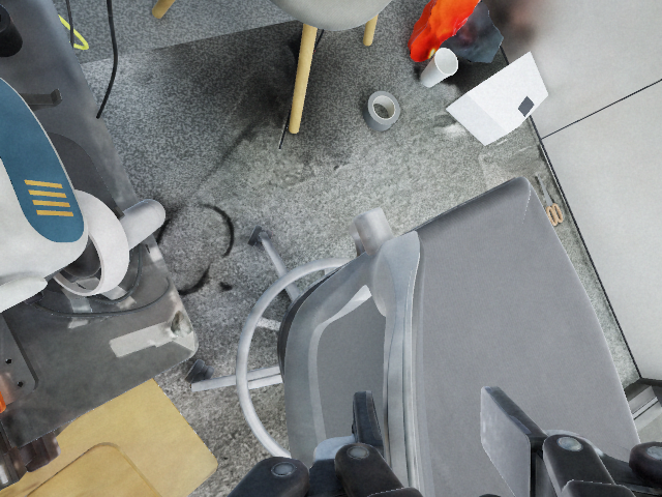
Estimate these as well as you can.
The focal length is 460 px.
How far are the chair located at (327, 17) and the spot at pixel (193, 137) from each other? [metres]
~0.542 metres
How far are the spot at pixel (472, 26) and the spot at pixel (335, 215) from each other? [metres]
~0.849 metres
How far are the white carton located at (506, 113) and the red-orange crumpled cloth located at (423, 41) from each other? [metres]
~0.364 metres
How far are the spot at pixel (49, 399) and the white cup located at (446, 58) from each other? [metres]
~1.470 metres
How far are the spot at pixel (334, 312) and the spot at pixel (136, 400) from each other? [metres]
~0.943 metres
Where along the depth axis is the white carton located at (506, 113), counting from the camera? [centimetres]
Close to 152.3 centimetres.
